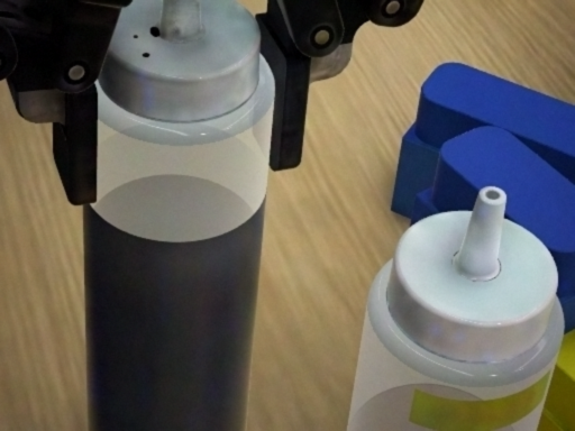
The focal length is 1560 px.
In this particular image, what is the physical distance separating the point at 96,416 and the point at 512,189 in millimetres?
145

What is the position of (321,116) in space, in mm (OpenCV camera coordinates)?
(14, -42, 654)

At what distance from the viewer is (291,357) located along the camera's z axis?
0.55 meters

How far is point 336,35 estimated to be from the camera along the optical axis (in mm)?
375

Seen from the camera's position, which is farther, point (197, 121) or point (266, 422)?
point (266, 422)

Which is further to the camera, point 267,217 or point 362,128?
point 362,128

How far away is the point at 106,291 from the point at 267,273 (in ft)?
0.57

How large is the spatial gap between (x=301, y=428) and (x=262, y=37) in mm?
180

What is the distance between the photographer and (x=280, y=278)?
581 millimetres

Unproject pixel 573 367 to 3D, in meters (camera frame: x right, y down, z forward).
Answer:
(0.088, 0.047, 0.479)

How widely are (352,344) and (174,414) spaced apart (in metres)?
0.14

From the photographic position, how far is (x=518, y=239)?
378mm

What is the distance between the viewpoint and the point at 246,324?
43.0cm

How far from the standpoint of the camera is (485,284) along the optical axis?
366mm

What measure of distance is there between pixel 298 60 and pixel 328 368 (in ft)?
0.63

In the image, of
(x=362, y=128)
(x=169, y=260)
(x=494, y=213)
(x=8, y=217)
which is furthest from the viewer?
(x=362, y=128)

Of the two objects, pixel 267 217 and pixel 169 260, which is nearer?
pixel 169 260

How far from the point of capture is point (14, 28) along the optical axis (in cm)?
34.9

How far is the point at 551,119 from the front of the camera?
57.0 centimetres

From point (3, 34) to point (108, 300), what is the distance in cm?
9.6

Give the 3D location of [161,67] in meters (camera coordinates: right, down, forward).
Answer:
(-0.030, -0.035, 0.365)

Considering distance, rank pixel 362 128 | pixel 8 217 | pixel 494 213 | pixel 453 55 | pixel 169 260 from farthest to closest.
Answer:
pixel 453 55, pixel 362 128, pixel 8 217, pixel 169 260, pixel 494 213

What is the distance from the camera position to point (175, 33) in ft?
1.22
